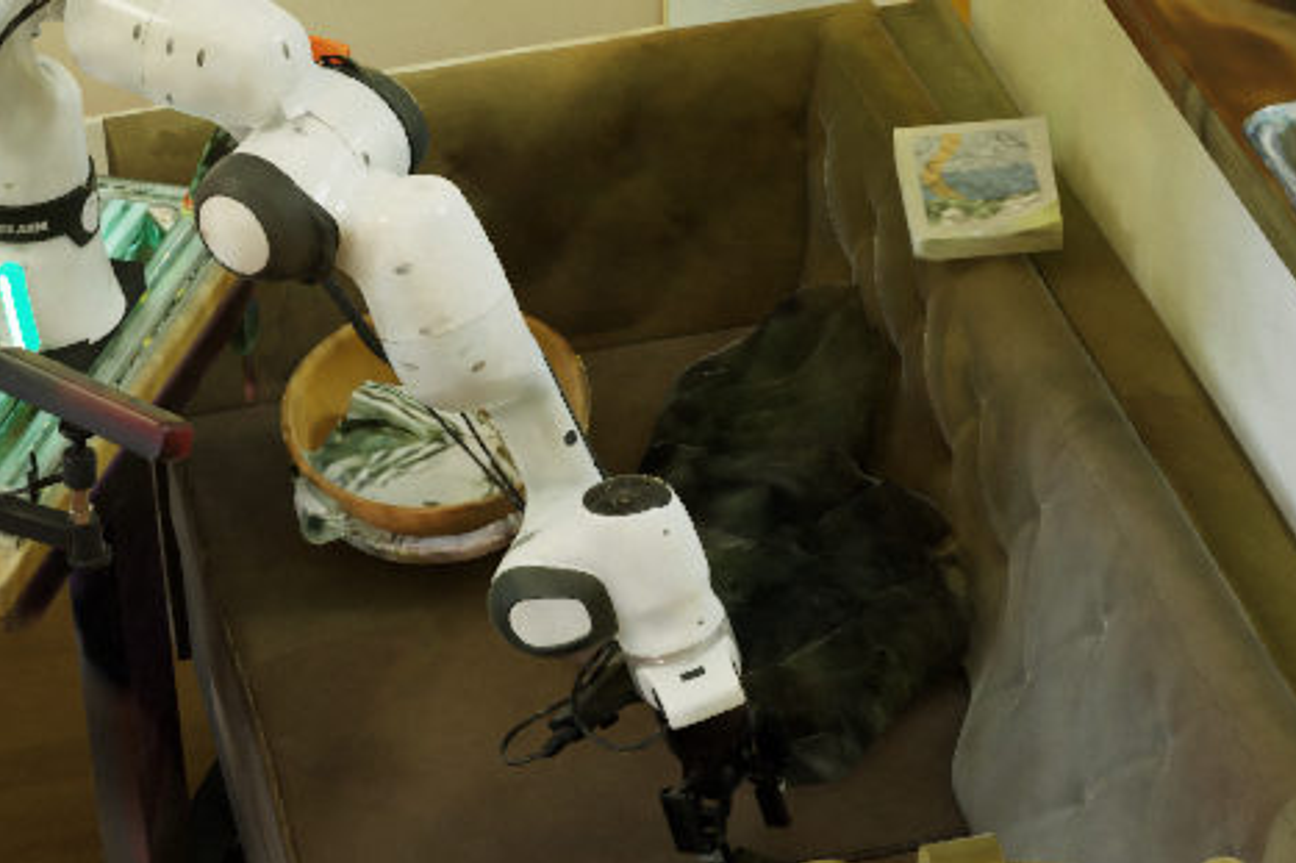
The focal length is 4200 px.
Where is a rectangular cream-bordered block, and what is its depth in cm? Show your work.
Pixel: (969, 203)
Opposite edges: (902, 195), (1054, 182)
Span in pixels = √((1054 - 902)² + (195 - 182)²) = 153 px
Actual span ≈ 13.3 cm
Distance = focal length × actual span / span in pixels = 4200 × 13.3 / 153 = 365.1 cm
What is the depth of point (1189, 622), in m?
3.265
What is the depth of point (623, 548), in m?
3.321
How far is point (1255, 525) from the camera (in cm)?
340.7
